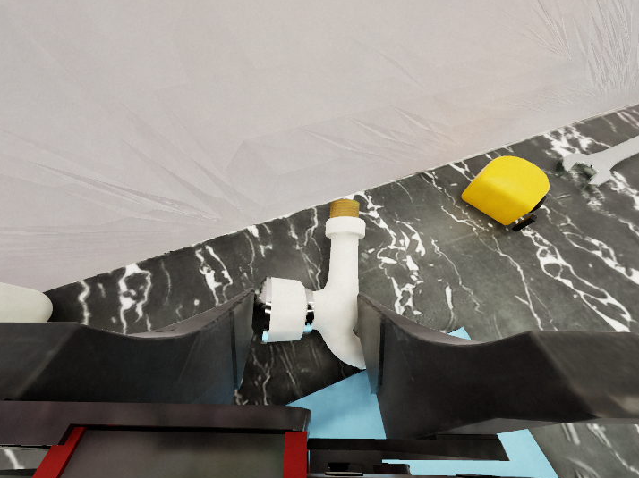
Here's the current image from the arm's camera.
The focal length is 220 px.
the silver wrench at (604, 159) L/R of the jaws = right
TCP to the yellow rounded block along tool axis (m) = 0.080
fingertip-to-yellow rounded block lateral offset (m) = right 0.179
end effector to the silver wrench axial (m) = 0.159
